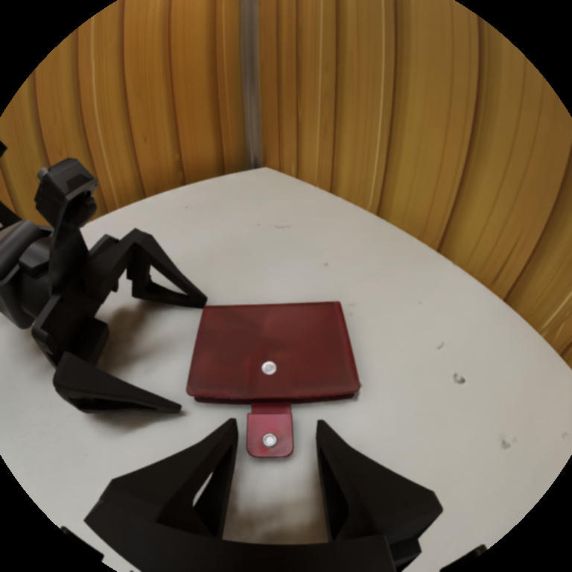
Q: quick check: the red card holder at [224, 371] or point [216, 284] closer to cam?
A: The red card holder at [224, 371]
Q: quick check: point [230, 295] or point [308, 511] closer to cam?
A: Point [308, 511]
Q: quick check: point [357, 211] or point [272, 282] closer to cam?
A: Point [272, 282]
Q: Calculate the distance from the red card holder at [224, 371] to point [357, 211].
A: 31.8 centimeters
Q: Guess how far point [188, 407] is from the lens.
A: 12.9 centimeters
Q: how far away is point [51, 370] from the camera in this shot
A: 12.9 centimeters
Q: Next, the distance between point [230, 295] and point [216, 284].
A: 2.3 centimeters
